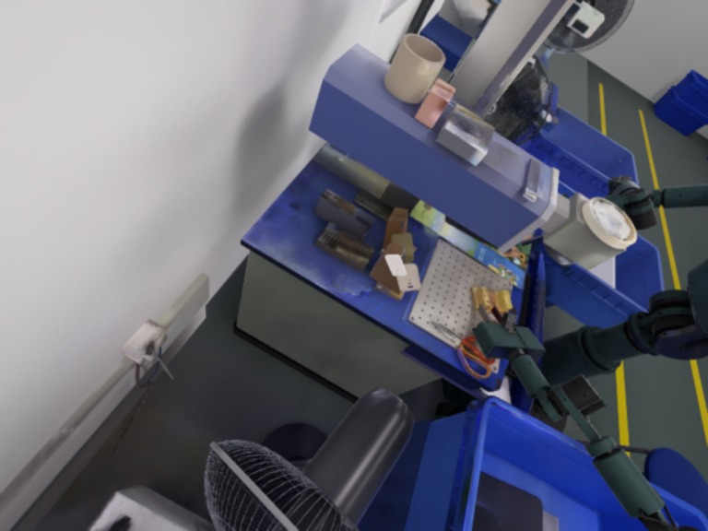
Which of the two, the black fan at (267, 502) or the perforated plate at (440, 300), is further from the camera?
perforated plate
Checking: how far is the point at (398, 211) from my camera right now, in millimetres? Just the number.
877
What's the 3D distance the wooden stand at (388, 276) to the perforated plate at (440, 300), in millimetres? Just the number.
181
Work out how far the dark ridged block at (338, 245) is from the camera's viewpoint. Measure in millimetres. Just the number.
870
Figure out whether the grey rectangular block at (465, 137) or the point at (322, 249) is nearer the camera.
grey rectangular block at (465, 137)
